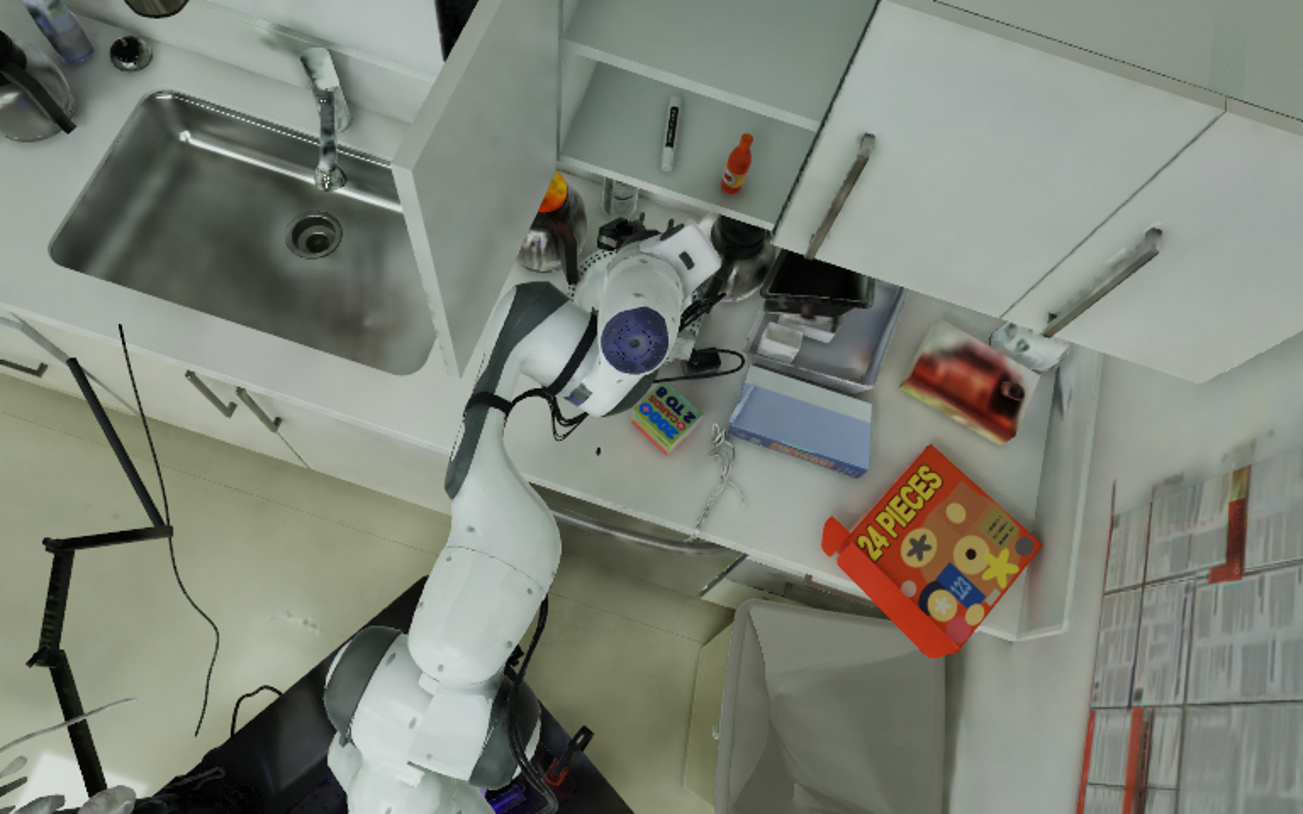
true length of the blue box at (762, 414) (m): 0.25
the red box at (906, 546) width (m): 0.27
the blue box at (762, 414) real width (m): 0.14
